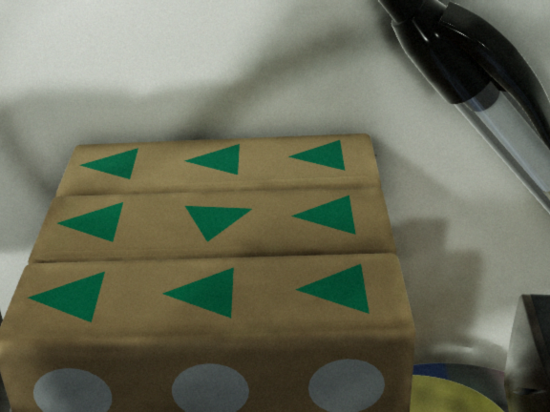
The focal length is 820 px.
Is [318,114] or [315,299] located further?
[318,114]

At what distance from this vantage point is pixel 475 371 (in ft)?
0.60

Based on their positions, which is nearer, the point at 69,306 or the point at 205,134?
the point at 69,306

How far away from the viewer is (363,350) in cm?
10.8

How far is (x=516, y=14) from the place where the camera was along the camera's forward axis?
0.14 metres

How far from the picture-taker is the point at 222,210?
13.2cm

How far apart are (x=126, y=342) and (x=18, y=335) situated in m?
0.01

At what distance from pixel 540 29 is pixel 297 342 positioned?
0.07 meters

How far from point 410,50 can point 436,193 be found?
3.6cm

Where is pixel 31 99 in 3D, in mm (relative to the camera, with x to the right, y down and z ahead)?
(-44, -19, 150)

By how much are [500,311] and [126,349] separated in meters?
0.10

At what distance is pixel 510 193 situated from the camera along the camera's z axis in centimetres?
16.2

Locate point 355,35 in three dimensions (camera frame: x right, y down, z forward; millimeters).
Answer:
(14, -30, 144)

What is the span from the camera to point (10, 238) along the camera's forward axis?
6.54 inches

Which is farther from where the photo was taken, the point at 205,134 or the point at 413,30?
the point at 205,134

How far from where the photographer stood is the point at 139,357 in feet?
0.35

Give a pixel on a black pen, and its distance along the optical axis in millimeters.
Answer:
[476, 89], 138 millimeters

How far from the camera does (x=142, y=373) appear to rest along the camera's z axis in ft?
0.36
